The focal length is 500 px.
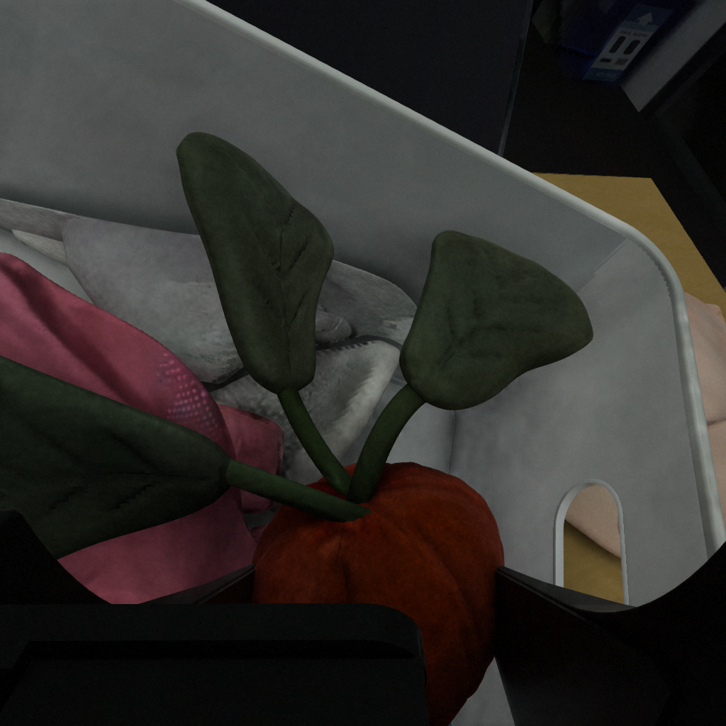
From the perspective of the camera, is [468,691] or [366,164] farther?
[366,164]

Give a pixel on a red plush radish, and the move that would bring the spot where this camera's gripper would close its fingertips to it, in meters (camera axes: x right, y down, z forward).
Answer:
(410, 543), offset (0.010, -0.019, -0.028)

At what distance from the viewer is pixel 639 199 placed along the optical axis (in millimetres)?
551

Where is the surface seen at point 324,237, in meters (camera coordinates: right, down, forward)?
(-0.014, -0.045, 0.179)

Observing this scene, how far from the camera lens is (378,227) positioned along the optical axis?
226 millimetres

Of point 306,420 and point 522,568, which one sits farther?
point 522,568

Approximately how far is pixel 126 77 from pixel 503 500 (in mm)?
246

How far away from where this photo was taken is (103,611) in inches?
1.51

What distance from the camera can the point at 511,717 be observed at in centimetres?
18.8

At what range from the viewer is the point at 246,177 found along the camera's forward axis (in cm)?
14.8

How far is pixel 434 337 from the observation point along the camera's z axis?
14.3cm

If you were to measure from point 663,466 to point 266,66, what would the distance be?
199mm

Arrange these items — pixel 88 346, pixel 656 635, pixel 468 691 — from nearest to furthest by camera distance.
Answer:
1. pixel 656 635
2. pixel 468 691
3. pixel 88 346

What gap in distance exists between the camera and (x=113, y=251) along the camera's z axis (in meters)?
0.23

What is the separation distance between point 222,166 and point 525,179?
117 mm

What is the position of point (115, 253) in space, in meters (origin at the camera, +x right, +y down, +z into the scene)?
(-0.116, -0.051, 0.232)

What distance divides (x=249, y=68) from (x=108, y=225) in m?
0.11

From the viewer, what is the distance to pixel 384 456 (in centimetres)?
13.5
